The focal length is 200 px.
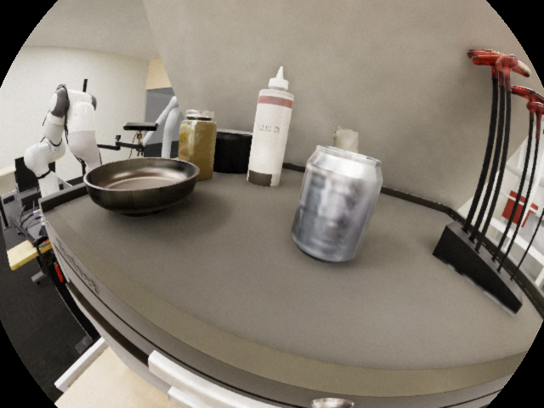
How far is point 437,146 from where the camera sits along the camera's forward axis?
29.1cm

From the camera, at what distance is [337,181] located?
0.433ft

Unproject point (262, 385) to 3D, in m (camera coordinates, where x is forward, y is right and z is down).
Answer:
(0.071, -0.005, 0.088)

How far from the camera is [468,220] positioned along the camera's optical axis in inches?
6.85

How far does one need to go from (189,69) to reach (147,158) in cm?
23.6

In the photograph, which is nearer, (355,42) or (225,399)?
(225,399)

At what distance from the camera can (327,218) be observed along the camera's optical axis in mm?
141

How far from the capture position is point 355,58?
233 mm

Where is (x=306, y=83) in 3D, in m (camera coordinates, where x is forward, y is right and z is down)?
(0.303, 0.059, -0.206)

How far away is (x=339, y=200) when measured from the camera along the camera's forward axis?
0.134m

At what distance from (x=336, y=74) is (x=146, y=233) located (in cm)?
33.6

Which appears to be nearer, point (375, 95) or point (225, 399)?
point (225, 399)

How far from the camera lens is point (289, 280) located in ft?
0.444

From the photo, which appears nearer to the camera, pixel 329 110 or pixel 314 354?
pixel 314 354

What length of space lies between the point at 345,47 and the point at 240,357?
35.9 centimetres

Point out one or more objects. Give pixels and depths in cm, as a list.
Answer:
- white glue bottle (273, 129): 28.8 cm
- silver cylindrical container (342, 231): 14.1 cm
- dark shallow round container (147, 189): 14.1 cm

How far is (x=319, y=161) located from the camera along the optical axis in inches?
5.56

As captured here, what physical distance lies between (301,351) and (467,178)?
1.622 feet
